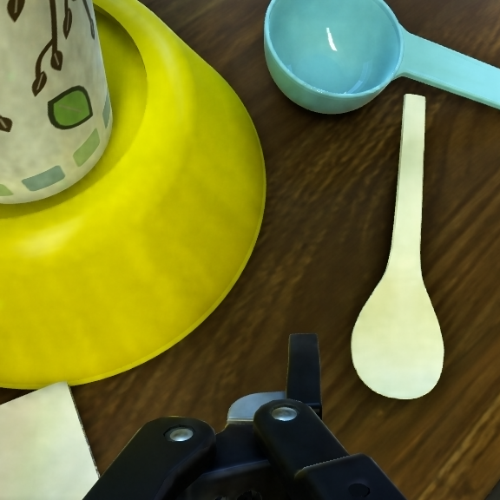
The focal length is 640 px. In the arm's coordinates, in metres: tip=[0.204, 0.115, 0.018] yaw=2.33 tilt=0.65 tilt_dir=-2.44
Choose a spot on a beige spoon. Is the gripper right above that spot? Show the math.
Beige spoon: at (412, 351)
Going straight down, the gripper lands at: (362, 405)
Offset right in the picture ≈ 0.021 m
Offset up in the picture ≈ 0.022 m
Picture right, in the arm's axes = (cos(yaw), sin(yaw)) = (cos(2.33), sin(2.33)) = (-0.688, 0.725)
Picture up, in the arm's axes = (-sin(yaw), cos(yaw)) = (-0.725, -0.688)
Move = offset right × picture right + offset up × picture up = 0.021 × (-0.688, 0.725) + 0.022 × (-0.725, -0.688) = (-0.030, 0.000) m
Goal = tip + move = (0.204, 0.115) + (-0.030, 0.000) = (0.174, 0.115) m
Length of the move = √((-0.030)² + 0.000²) = 0.030 m
Lined up (within 0.02 m)? 0.030 ≥ 0.02, so no
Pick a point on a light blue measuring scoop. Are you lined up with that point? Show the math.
Light blue measuring scoop: at (328, 70)
Going straight down, the gripper lands at: (362, 405)
Offset right in the picture ≈ -0.011 m
Offset up in the picture ≈ 0.155 m
Picture right, in the arm's axes = (cos(yaw), sin(yaw)) = (cos(2.33), sin(2.33)) = (-0.688, 0.725)
Picture up, in the arm's axes = (-sin(yaw), cos(yaw)) = (-0.725, -0.688)
Move = offset right × picture right + offset up × picture up = -0.011 × (-0.688, 0.725) + 0.155 × (-0.725, -0.688) = (-0.105, -0.115) m
Goal = tip + move = (0.204, 0.115) + (-0.105, -0.115) = (0.099, 0.000) m
Length of the move = √((-0.105)² + (-0.115)²) = 0.156 m
Lined up (within 0.02 m)? 0.156 ≥ 0.02, so no
